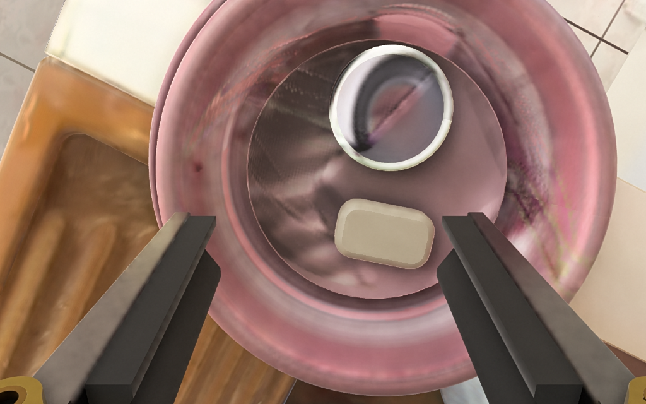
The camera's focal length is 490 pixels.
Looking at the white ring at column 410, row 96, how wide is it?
4.8 cm
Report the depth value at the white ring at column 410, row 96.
19.1 cm
